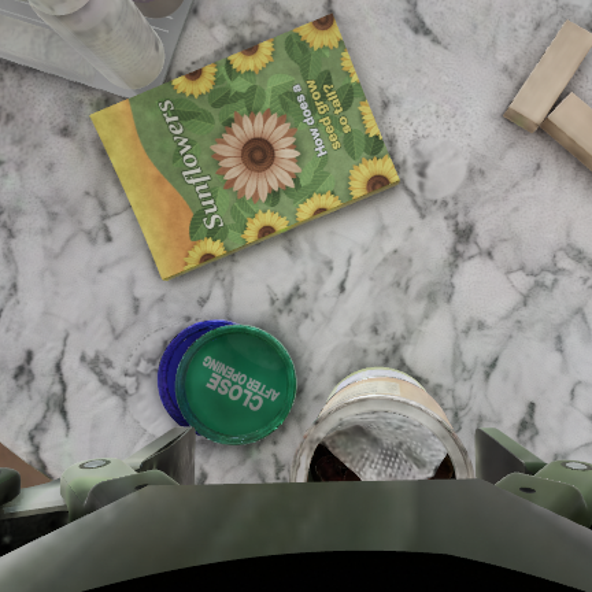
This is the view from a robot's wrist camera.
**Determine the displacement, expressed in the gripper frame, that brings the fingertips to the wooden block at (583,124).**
Right by 172 millimetres; up by 179 millimetres; forward by 156 millimetres.

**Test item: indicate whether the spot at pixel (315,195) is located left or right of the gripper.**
Left.

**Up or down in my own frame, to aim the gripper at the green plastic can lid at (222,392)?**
Down.

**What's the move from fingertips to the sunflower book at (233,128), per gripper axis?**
Left by 75 millimetres; up by 182 millimetres; forward by 170 millimetres.

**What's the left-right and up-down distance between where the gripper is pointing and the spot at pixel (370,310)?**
Right by 25 millimetres; up by 49 millimetres.

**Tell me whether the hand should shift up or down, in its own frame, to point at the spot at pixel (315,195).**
Up.

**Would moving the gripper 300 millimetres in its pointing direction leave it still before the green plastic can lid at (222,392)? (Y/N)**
N.

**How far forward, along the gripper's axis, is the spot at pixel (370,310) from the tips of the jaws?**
181 millimetres.

